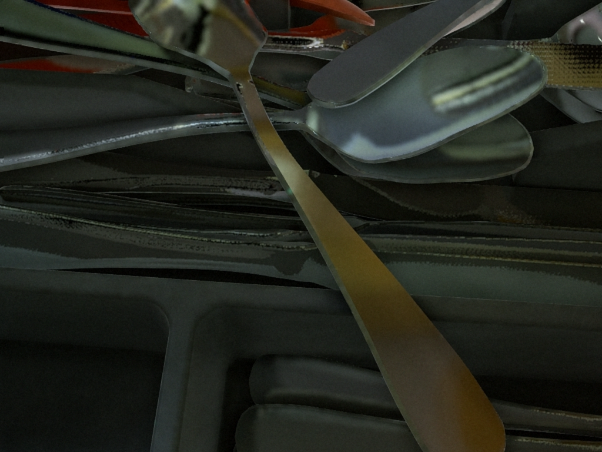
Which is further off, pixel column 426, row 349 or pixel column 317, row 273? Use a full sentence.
Between pixel column 426, row 349 and pixel column 317, row 273, the greater distance from the camera belongs to pixel column 317, row 273.
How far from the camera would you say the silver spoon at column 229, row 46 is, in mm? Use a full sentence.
Relative to the camera, the silver spoon at column 229, row 46 sits at a depth of 196 mm.
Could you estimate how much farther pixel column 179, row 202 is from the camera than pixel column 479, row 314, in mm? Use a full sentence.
Pixel column 179, row 202 is more remote from the camera than pixel column 479, row 314 by 57 mm.
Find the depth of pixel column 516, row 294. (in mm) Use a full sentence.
The estimated depth of pixel column 516, row 294 from the camera is 203 mm.
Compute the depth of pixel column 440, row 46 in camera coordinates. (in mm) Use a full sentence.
The range from the camera to pixel column 440, row 46 is 218 mm.
